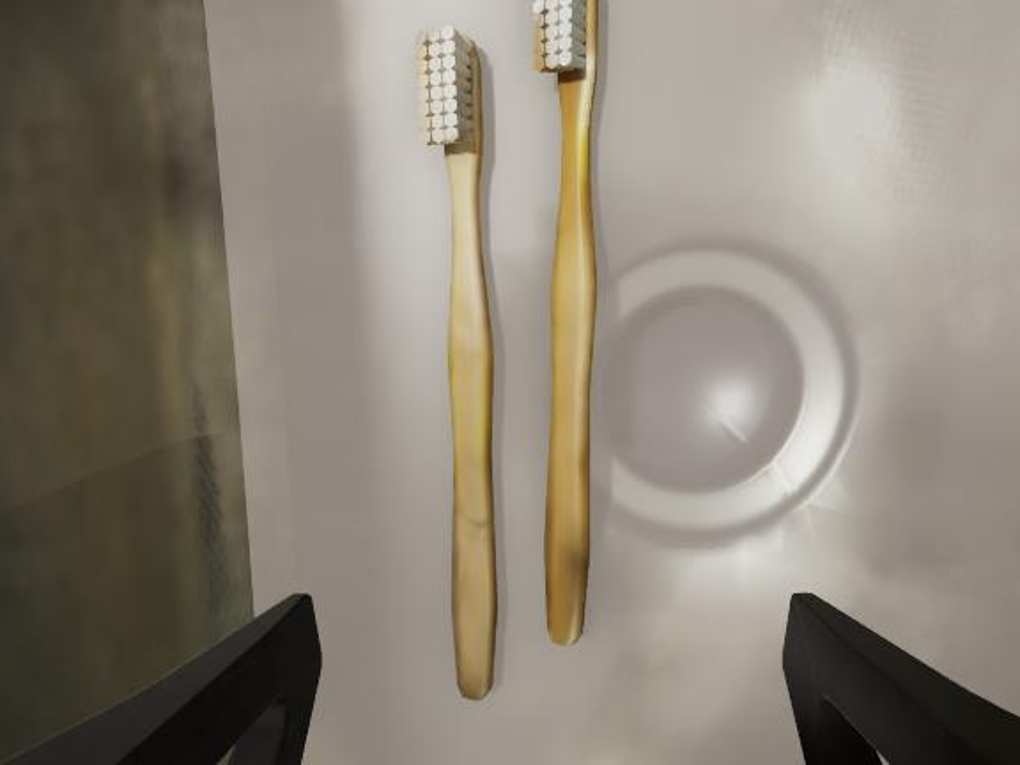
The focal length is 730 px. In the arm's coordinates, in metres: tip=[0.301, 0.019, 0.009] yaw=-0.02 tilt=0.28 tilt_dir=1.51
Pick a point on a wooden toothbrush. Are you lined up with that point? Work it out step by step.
Wooden toothbrush: pixel (443, 98)
Going straight down, the gripper lands at: (544, 463)
Offset right in the image ≈ -0.025 m
Offset up in the image ≈ 0.099 m
Image right, in the arm's axes = (cos(yaw), sin(yaw)) = (cos(-0.02), sin(-0.02)) = (1.000, -0.020)
Image up, in the arm's axes = (-sin(yaw), cos(yaw)) = (0.020, 1.000)
Move = offset right × image right + offset up × image up = -0.025 × (1.000, -0.020) + 0.099 × (0.020, 1.000) = (-0.023, 0.100) m
Target = tip + move = (0.301, 0.019) + (-0.023, 0.100) = (0.278, 0.119) m
Distance to move = √((-0.023)² + 0.100²) = 0.103 m
Lined up (within 0.02 m)? 0.103 ≥ 0.02, so no
